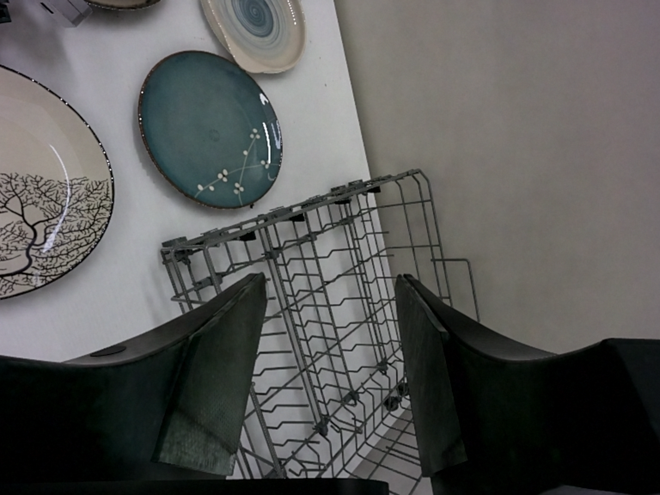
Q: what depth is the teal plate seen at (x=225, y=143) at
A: 55.5 cm.
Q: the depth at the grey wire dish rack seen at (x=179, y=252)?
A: 46.9 cm.
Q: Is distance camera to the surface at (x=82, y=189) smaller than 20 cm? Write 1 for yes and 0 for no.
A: 0
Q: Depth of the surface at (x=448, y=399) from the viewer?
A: 8.0 cm.
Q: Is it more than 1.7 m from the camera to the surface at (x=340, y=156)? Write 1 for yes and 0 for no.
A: 0
